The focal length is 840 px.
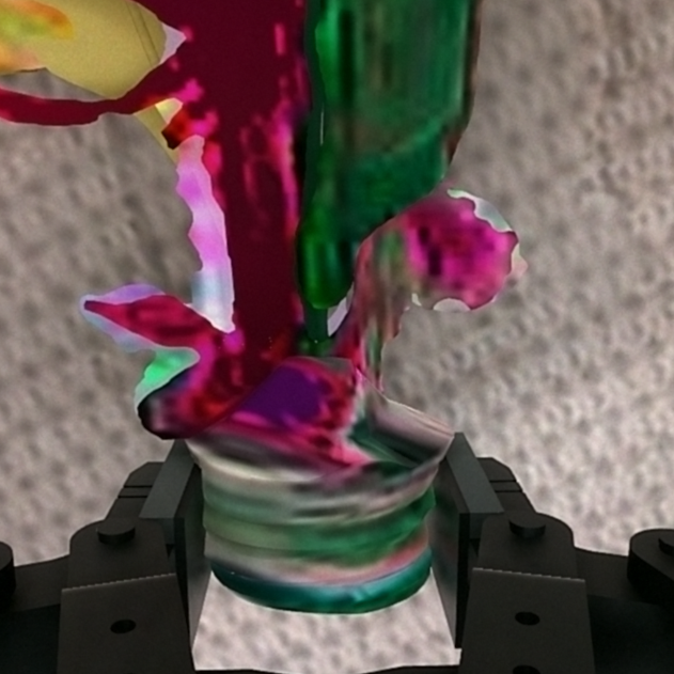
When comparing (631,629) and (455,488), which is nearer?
(631,629)

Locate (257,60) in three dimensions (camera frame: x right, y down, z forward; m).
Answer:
(-0.012, -0.042, 0.128)

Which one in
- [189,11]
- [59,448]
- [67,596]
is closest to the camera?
[67,596]

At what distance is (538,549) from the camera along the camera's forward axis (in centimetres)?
10.8

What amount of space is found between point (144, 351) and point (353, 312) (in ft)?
0.216

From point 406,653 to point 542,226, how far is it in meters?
0.109

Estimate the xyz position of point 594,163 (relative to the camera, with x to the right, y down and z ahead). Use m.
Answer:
(0.056, -0.038, 0.183)

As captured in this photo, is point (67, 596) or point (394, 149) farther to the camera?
point (394, 149)

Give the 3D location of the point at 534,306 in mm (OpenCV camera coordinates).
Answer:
(44, -7, 190)

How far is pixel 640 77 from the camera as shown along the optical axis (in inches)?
7.04

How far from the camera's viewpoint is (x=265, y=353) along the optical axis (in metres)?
0.139

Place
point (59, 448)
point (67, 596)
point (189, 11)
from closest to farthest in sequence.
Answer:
point (67, 596) → point (189, 11) → point (59, 448)

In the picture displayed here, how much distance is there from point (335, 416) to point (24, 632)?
2.17 inches

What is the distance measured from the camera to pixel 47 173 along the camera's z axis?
7.08 inches

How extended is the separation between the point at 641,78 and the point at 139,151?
108 mm

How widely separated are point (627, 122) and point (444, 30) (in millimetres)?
63

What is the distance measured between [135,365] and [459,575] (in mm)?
96

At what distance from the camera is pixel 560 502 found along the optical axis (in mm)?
201

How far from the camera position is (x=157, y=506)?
123mm

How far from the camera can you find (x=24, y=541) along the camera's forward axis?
199 mm

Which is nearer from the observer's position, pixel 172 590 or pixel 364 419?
pixel 172 590

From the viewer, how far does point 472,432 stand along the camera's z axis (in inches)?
7.73

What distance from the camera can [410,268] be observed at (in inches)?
6.00
